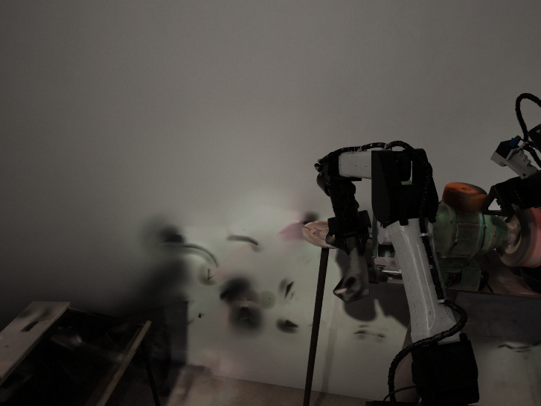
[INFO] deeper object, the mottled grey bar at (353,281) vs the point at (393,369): mottled grey bar at (353,281)
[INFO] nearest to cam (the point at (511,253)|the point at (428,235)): point at (428,235)
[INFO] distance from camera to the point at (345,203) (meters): 0.905
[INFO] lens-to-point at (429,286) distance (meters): 0.606
